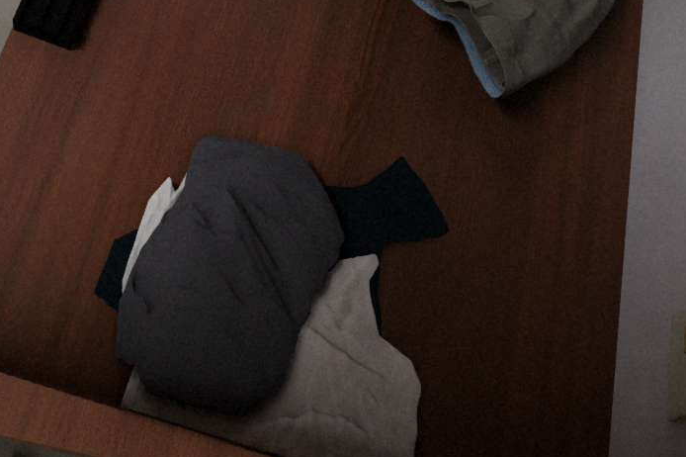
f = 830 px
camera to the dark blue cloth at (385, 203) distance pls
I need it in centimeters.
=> It's 101.9 cm away.
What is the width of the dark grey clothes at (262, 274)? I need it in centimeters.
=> My estimate is 18.8 cm.
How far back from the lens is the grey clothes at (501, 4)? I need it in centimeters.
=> Looks like 107.6 cm.
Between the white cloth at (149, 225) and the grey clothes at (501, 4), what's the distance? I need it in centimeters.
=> Around 53.0 cm, point to point.
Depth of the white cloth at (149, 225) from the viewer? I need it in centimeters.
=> The depth is 89.6 cm.
